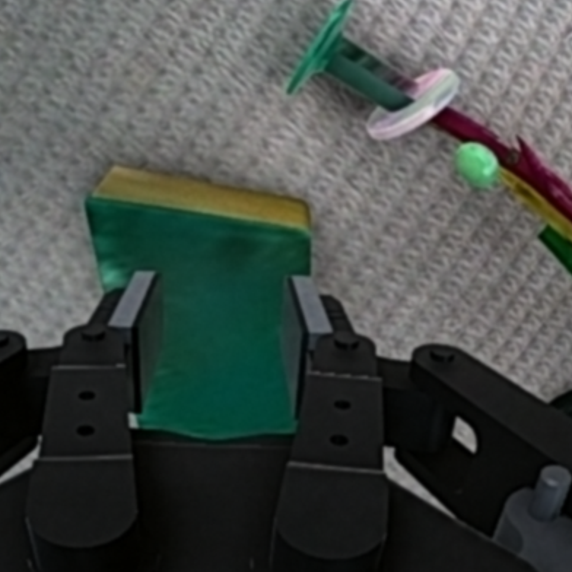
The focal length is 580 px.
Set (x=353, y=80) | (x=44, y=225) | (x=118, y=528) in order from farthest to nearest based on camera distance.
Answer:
(x=44, y=225) → (x=353, y=80) → (x=118, y=528)

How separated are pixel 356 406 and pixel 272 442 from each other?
0.014 metres

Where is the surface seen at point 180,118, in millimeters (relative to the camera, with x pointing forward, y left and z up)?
(203, 38, 61)

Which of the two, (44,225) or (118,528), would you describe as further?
(44,225)

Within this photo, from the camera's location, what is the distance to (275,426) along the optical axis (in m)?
0.223

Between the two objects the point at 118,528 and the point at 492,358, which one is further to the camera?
the point at 492,358

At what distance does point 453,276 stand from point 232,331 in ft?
0.310

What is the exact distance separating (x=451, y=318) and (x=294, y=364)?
0.130 m

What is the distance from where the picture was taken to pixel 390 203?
0.725 feet

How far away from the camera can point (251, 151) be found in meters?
0.209

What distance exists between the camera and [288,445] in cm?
8.7

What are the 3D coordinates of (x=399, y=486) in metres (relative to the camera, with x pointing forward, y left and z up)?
(0.078, -0.016, -0.028)

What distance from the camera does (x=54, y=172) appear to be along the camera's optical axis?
0.206 meters

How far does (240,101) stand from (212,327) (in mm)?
82

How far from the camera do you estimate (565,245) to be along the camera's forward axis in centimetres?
17.9

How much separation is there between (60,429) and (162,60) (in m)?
0.158

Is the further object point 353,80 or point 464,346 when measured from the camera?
point 464,346

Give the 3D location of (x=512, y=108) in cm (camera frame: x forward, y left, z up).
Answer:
(21.1, -9.1, 6.6)

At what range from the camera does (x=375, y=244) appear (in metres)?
0.227

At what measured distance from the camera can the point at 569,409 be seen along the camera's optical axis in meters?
0.257

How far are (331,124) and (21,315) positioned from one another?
0.150 m

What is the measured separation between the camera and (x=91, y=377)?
0.087m

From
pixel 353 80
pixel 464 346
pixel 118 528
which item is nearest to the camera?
pixel 118 528
